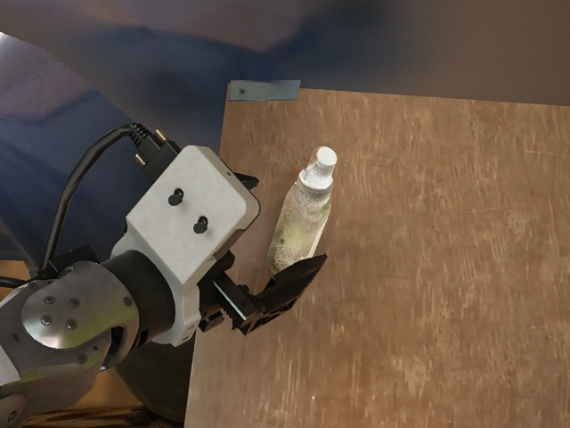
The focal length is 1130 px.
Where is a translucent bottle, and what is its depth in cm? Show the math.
Position in the image: (295, 216)
Endpoints: (283, 204), (326, 219)
Apparent size = sqrt((326 - 283)^2 + (219 - 204)^2) = 46 px
Physical size: about 2.8 cm
Depth = focal length * physical size / apparent size = 1130 * 2.8 / 46 = 68.8 cm
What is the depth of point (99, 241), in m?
0.81
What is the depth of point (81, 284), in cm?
56.3
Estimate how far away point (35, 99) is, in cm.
63.4
